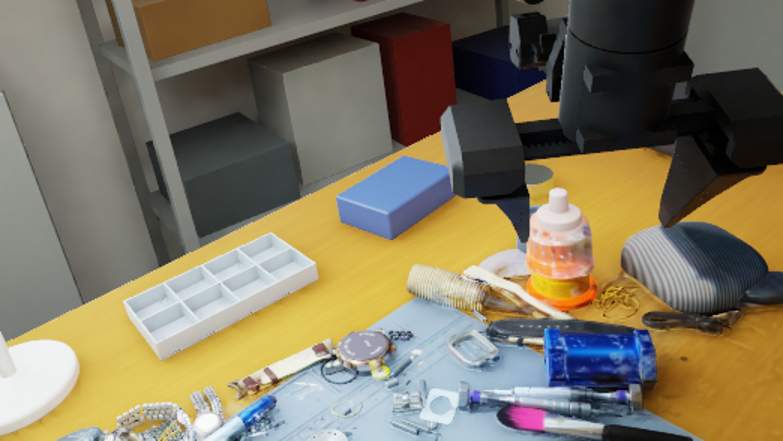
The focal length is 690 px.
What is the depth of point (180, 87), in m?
1.840
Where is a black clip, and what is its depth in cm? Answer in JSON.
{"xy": [681, 317], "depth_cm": 54.4}
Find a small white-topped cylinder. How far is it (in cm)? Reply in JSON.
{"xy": [213, 422], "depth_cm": 50.8}
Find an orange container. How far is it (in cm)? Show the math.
Pixel: (551, 228)
Edges: (526, 250), (592, 247)
Size in the image = sqrt((592 - 526)^2 + (250 - 247)^2) = 66 px
Real size: about 5.2 cm
Distance = focal length * real size / size in the image = 690 * 5.2 / 66 = 54.4 cm
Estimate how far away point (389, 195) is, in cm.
74.7
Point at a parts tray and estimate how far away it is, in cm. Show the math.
Pixel: (245, 287)
Edges: (139, 332), (297, 250)
Size in the image = sqrt((297 - 139)^2 + (332 - 250)^2) = 178 px
Real size: about 17.7 cm
Distance = focal length * real size / size in the image = 690 * 17.7 / 178 = 68.6 cm
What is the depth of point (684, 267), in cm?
54.8
